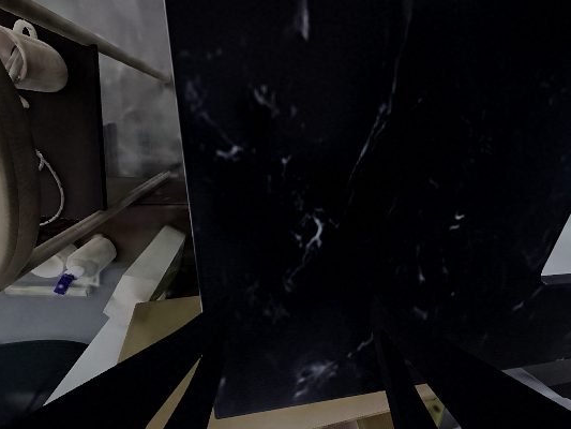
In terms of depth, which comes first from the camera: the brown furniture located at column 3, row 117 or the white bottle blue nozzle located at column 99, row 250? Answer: brown furniture
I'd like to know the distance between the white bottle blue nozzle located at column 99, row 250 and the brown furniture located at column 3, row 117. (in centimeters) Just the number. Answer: 48.5
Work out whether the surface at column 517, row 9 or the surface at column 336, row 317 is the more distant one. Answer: surface at column 336, row 317
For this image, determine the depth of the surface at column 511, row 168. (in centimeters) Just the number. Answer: 15.1
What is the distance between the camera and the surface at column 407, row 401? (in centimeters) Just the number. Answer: 7.8
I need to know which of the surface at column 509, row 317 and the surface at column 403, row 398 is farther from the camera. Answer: surface at column 509, row 317
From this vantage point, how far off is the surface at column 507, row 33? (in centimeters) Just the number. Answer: 12.0
